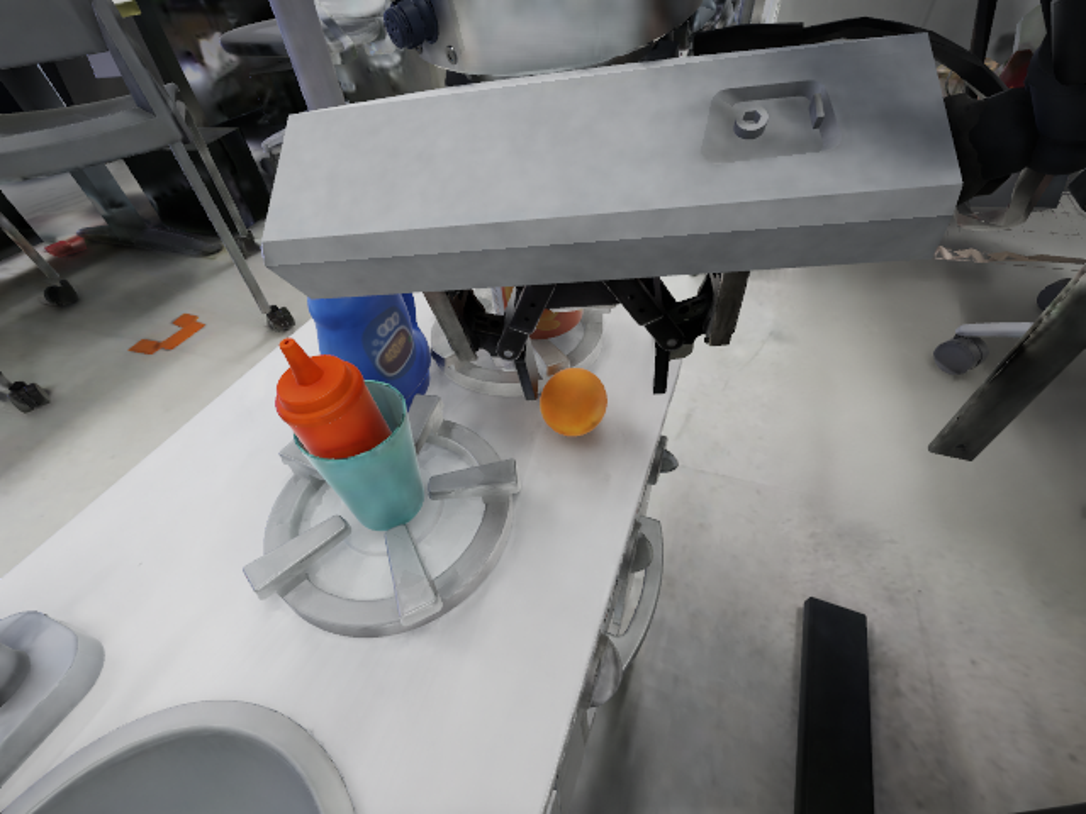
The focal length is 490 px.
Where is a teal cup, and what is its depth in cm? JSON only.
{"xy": [377, 487], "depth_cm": 22.1}
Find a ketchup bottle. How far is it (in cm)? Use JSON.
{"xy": [309, 404], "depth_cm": 18.4}
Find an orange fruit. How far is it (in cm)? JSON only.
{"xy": [586, 399], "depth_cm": 28.0}
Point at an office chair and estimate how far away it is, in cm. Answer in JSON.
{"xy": [956, 358], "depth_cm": 93.1}
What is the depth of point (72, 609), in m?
0.24
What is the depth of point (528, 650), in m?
0.22
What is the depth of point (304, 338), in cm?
39.3
